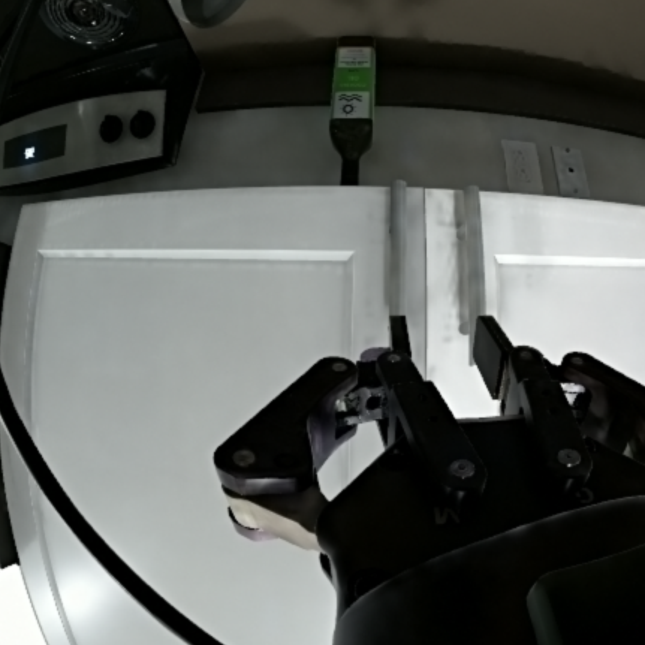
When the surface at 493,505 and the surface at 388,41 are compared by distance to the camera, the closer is the surface at 493,505.
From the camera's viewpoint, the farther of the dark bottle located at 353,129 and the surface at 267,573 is the dark bottle located at 353,129.
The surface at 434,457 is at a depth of 75 mm.
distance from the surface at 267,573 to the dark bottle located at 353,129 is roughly 589 mm
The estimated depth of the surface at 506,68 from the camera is 580 mm.
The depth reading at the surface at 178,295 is 305 mm.
